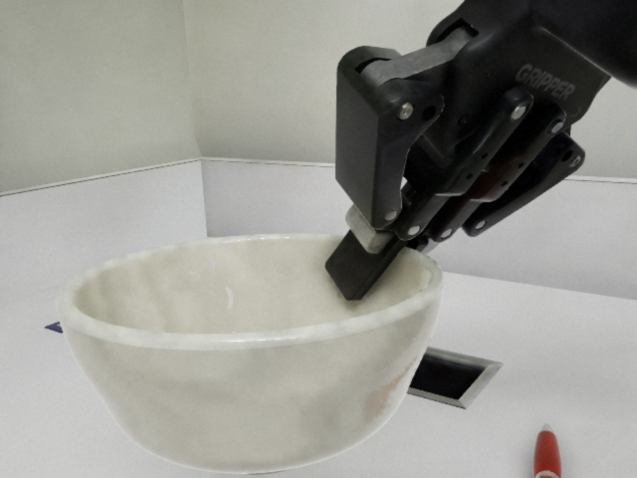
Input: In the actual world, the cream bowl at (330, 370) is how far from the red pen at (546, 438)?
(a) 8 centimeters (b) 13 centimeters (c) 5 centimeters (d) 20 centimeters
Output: (d)
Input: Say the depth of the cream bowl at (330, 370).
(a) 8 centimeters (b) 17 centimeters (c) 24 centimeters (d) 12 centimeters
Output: (b)
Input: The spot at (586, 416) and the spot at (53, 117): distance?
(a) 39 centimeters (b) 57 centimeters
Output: (b)
